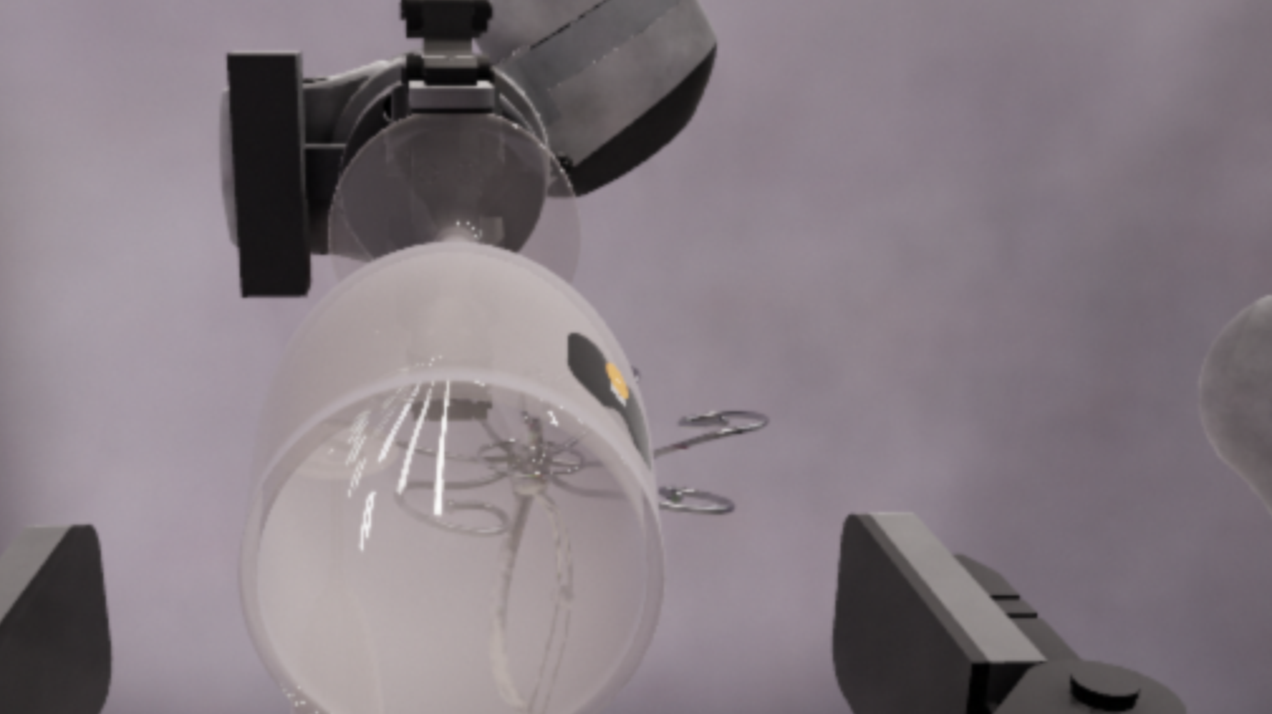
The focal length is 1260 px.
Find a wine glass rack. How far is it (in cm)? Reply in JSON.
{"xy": [760, 422], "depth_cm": 64.8}
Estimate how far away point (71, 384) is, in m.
0.898
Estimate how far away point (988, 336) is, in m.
0.921
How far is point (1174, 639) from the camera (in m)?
1.009
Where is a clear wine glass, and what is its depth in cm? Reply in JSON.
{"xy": [430, 450], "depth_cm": 23.6}
